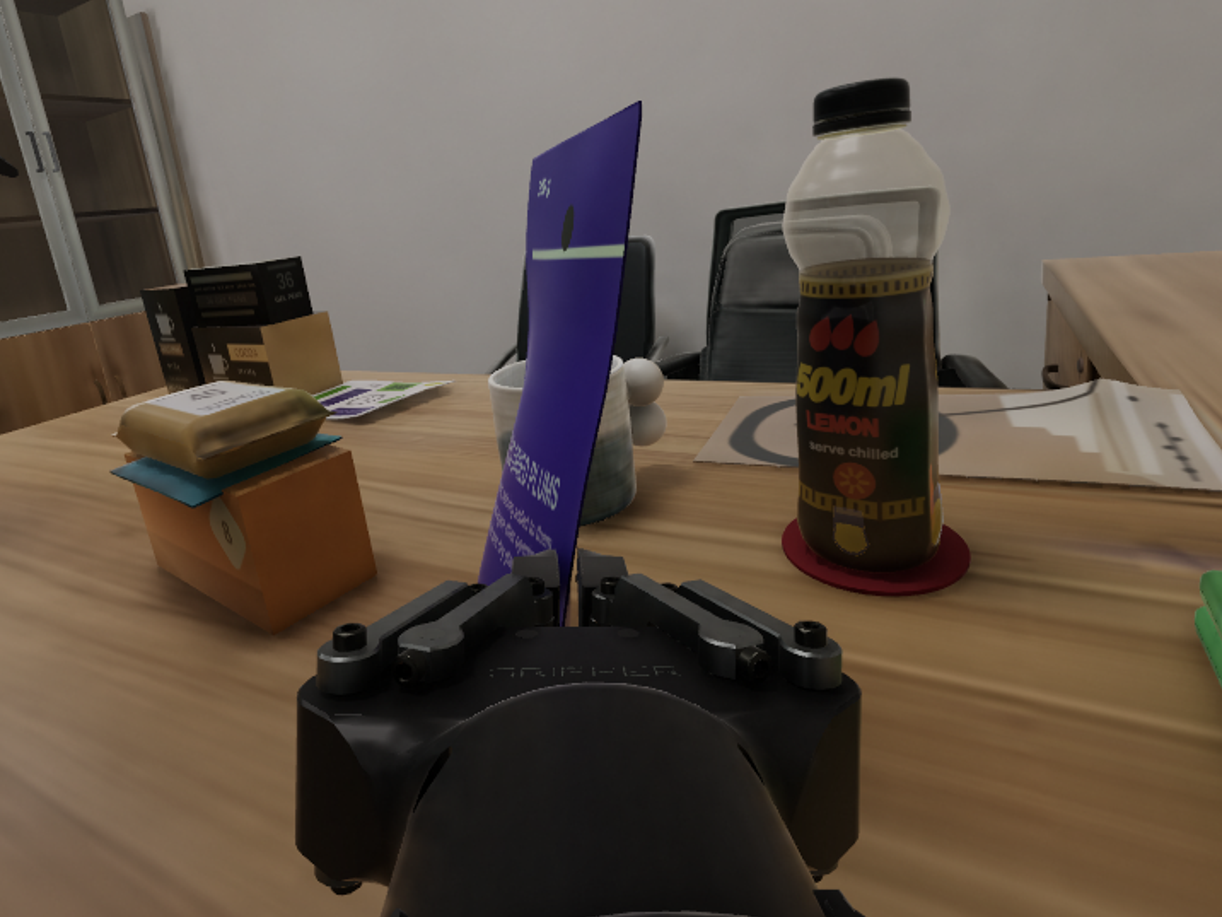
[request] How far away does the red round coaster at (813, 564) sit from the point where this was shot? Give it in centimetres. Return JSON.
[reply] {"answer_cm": 34.6}
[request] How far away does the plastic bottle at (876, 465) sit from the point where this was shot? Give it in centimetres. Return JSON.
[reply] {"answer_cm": 31.3}
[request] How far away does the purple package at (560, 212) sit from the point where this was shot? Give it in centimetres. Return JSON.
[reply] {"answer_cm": 25.4}
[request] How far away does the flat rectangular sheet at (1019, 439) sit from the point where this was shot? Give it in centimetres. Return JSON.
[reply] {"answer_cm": 46.4}
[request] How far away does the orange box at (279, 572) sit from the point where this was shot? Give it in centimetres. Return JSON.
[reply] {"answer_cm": 34.7}
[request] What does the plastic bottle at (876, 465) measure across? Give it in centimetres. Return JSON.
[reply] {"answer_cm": 6.2}
